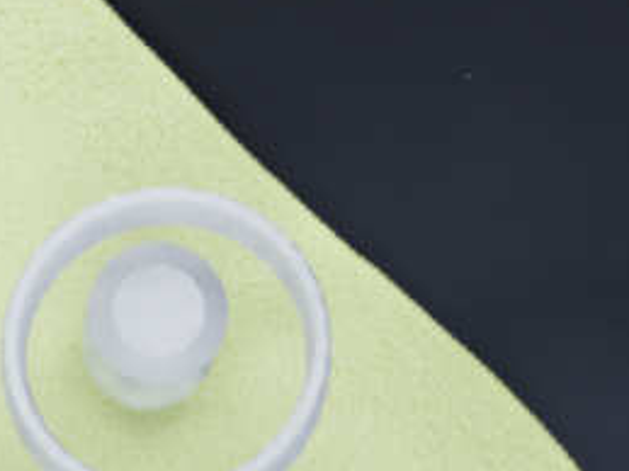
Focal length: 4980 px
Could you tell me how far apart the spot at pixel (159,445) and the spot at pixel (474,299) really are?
0.10m.
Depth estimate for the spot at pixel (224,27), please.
1.40m.
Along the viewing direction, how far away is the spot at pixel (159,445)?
1.36m.
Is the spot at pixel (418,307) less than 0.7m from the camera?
No.
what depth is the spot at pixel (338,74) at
1.40m.
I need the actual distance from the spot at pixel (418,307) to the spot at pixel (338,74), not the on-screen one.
0.07m.
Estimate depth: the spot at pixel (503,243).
1.38m.
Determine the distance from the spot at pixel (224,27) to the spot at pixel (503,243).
0.10m.
